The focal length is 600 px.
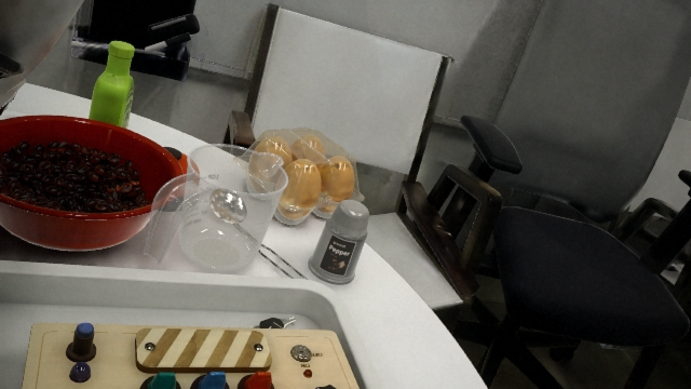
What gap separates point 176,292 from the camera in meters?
0.428

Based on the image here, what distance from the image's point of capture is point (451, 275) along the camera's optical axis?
1.171 m

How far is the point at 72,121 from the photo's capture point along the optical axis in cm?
52.9

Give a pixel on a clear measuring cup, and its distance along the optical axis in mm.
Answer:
(209,206), 457 mm

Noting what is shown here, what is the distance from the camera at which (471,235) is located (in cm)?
120.8

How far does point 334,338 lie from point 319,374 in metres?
0.039

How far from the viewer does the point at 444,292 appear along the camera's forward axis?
3.789ft

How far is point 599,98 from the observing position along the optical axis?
147.7 cm

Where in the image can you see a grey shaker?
[342, 245]

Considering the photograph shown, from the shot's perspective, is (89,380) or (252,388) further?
(252,388)

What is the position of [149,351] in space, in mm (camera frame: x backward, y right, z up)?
(-348, -114, -92)

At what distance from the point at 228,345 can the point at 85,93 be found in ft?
3.832

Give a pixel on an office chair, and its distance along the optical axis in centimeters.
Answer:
(596,161), 153.2 centimeters

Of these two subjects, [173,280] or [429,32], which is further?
[429,32]

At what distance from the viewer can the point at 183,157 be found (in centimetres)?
57.1

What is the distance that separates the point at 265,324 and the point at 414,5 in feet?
3.816

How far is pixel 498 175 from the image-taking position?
5.048ft

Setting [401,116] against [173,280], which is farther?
[401,116]

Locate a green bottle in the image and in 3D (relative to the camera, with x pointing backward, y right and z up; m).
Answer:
(107,109), at (-0.556, -0.222, 0.079)

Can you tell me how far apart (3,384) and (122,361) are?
0.067 metres

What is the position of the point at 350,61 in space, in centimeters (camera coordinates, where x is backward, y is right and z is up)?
(-140.9, 1.1, 31.5)
